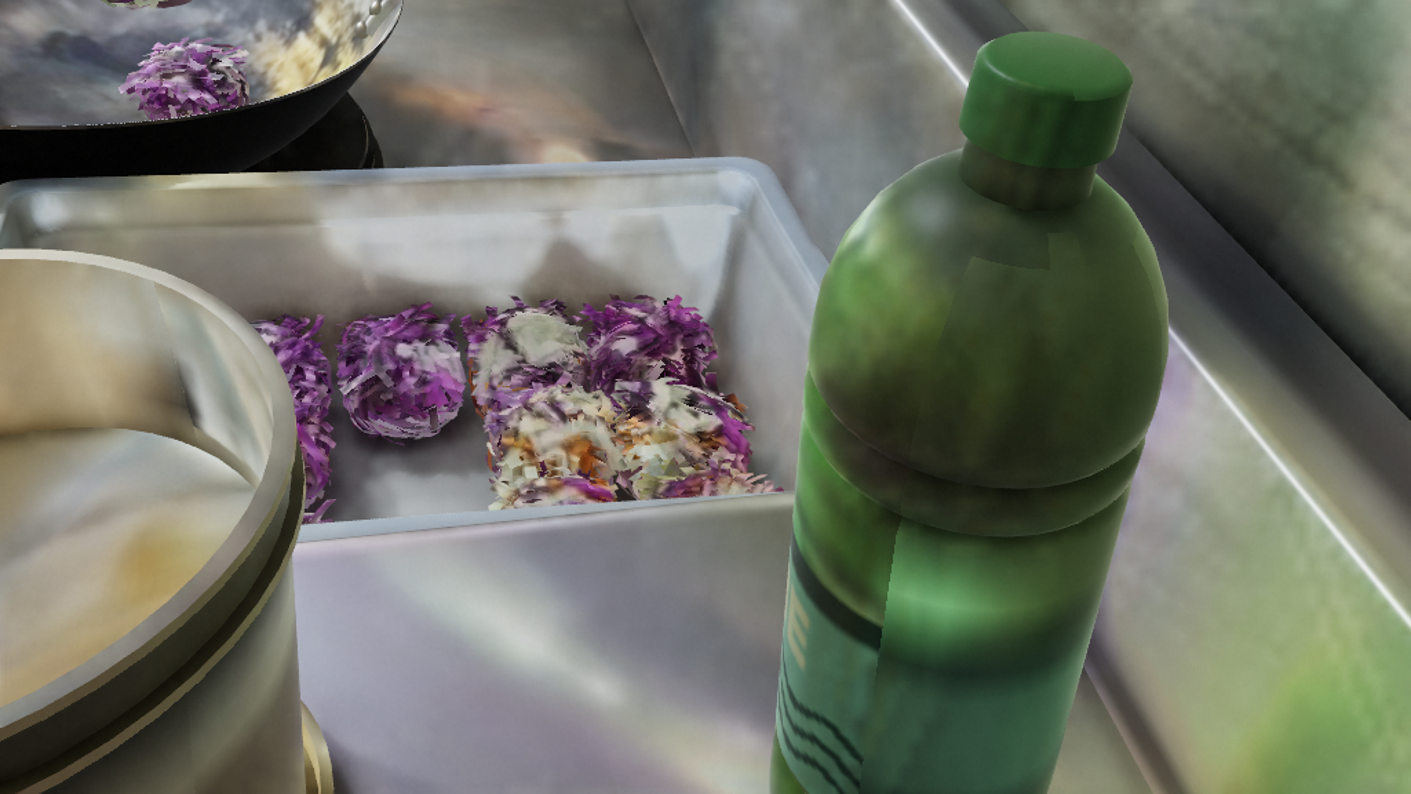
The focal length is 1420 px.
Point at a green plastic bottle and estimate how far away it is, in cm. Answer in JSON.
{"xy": [937, 586], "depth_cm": 30.9}
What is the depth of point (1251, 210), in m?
0.463
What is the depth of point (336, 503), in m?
0.695
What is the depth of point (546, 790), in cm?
42.6
